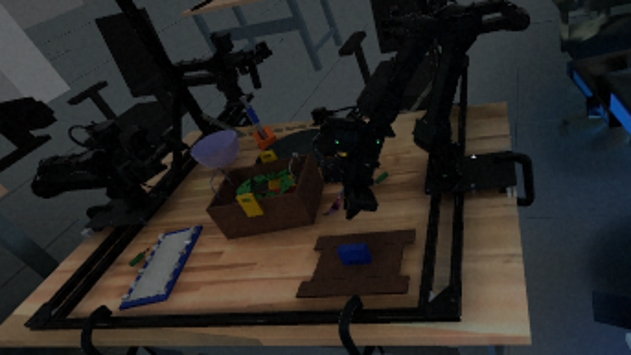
From where the picture was taken, the brown wooden board at (x=343, y=271) is about 85 cm away.
In the real scene, the brown wooden board at (x=343, y=271) and the box at (x=241, y=225) are separated by 32 cm, point to point.
Depth-wise, of the light purple bowl at (x=217, y=148) and the spot at pixel (x=411, y=295), the nearer is the spot at pixel (x=411, y=295).
The estimated distance from the light purple bowl at (x=217, y=148) to the blue white rectangular tray at (x=168, y=247) is 44 cm.
The box at (x=241, y=225) lies at roughly 106 cm from the camera.
